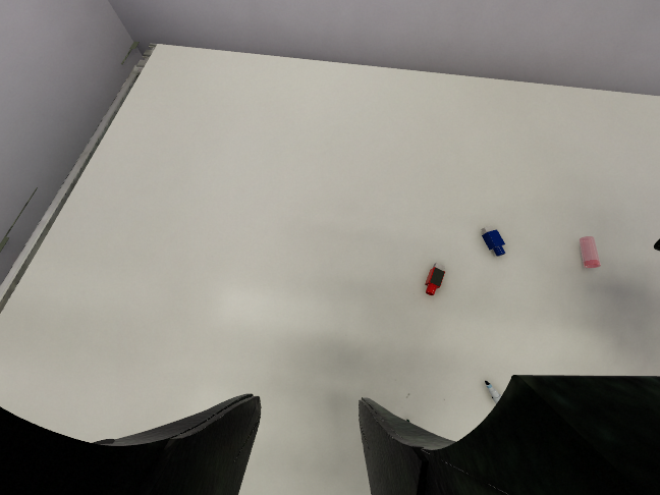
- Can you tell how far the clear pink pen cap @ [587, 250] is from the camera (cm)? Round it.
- 29 centimetres
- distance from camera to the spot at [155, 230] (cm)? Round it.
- 29 centimetres
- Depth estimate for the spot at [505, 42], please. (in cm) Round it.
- 40 centimetres
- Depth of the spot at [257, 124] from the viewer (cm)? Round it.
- 37 centimetres
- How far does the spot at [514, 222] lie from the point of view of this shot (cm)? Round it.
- 32 centimetres
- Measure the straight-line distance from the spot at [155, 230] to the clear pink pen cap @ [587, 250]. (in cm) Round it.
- 55 centimetres
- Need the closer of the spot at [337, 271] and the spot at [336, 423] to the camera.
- The spot at [336, 423]
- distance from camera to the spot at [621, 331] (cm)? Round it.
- 26 centimetres
